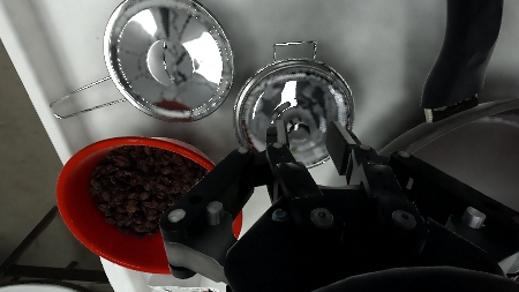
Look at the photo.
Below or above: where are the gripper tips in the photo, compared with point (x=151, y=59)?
Below

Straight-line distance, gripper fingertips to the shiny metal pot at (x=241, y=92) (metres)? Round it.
0.06 metres

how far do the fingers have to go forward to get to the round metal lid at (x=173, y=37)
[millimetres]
32 millimetres

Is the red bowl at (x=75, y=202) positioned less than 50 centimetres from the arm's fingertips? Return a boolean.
True

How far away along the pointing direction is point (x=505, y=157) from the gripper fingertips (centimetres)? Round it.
6 centimetres

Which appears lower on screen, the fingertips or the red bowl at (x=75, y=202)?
The red bowl at (x=75, y=202)

